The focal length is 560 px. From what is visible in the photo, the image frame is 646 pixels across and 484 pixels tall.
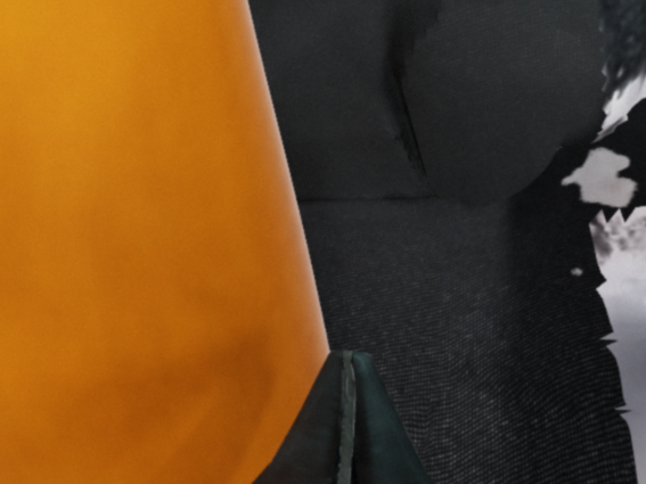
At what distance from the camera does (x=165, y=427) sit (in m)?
0.12

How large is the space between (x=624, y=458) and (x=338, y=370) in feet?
0.83

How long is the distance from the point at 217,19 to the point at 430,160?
0.775 ft

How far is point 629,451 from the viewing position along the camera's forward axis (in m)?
0.29

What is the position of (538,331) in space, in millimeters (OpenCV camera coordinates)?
(126, 51, 337)

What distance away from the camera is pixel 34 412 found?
0.11 meters

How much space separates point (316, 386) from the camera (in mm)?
85

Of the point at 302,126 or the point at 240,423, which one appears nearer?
the point at 240,423

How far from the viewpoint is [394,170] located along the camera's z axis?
0.34m

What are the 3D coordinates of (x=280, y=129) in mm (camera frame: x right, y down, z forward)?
(-26, -71, 347)

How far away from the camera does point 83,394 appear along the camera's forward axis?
10.7cm

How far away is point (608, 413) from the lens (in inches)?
11.88

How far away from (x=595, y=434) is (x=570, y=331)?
0.06 meters

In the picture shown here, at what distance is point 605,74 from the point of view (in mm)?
255

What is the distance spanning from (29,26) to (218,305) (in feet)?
0.19

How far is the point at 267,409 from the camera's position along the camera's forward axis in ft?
0.41

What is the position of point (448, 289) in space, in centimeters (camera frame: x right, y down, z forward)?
(7.2, 2.6, 33.0)

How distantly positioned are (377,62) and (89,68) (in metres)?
0.24

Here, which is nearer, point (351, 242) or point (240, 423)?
point (240, 423)

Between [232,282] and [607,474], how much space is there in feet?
0.82
